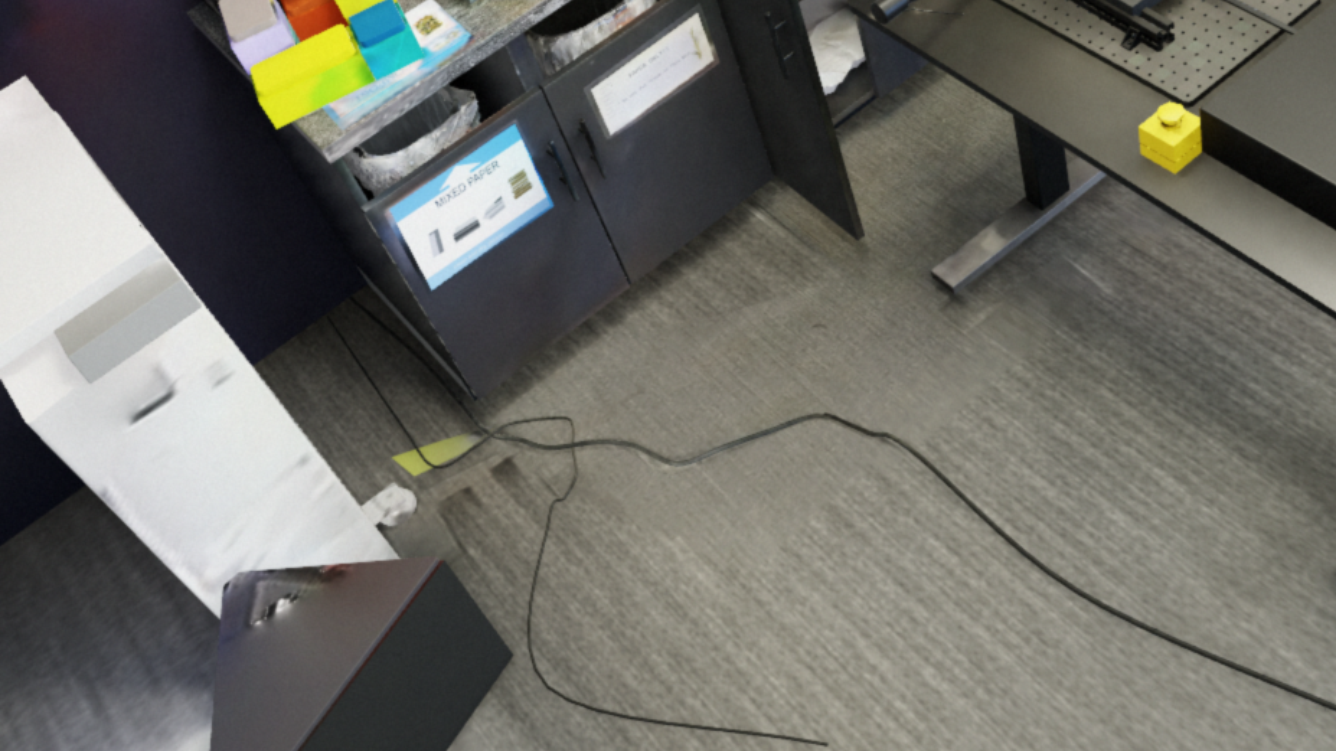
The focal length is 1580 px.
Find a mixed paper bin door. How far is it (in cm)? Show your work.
Pixel: (518, 283)
Opposite edges: (415, 299), (587, 193)
Apparent size = √((587 − 415)² + (299 − 193)²) = 202 px
Physical size ≈ 40.0 cm
Depth = focal length × physical size / apparent size = 1580 × 40.0 / 202 = 312.9 cm
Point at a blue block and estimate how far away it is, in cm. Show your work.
Pixel: (388, 29)
Opposite edges: (370, 7), (399, 69)
Apparent size = √((399 − 370)² + (69 − 7)²) = 68 px
Physical size ≈ 12.3 cm
Depth = focal length × physical size / apparent size = 1580 × 12.3 / 68 = 285.8 cm
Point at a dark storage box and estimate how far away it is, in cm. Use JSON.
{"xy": [348, 717], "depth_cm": 260.4}
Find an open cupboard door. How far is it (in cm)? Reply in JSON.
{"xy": [796, 81], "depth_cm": 303.7}
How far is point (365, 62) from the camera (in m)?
2.770
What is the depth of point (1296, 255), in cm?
216.6
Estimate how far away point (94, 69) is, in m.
3.052
